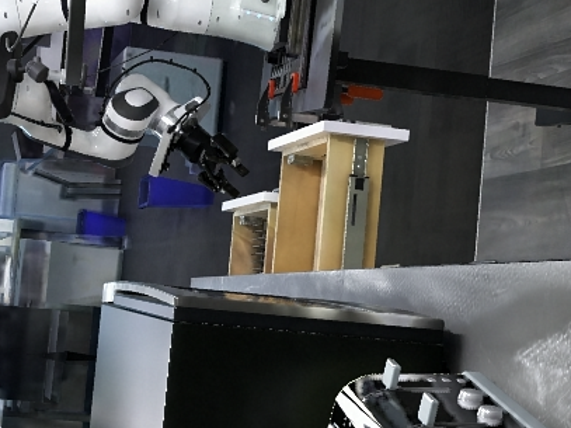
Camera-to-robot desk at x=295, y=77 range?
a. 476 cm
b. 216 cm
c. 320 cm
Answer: c
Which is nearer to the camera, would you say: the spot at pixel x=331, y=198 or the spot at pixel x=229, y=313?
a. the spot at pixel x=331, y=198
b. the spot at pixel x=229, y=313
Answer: b
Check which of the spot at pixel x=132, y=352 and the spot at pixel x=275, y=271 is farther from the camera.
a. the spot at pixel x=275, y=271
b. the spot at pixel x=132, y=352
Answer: a
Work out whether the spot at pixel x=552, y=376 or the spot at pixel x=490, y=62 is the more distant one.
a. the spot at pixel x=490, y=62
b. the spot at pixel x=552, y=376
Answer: a
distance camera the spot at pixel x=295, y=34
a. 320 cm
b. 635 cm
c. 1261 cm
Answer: a
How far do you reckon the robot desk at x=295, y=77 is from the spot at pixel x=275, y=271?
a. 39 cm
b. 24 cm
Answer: a
